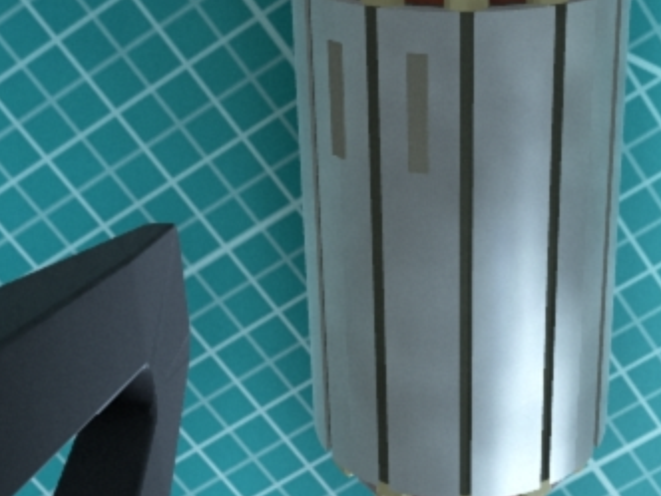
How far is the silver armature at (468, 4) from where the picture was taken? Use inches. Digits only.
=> 3.8
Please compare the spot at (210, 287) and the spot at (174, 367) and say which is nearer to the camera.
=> spot at (174, 367)
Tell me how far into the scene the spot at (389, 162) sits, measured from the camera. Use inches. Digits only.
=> 4.1
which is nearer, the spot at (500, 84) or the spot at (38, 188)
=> spot at (500, 84)
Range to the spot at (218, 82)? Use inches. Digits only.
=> 5.2
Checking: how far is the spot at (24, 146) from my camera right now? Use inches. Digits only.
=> 5.4
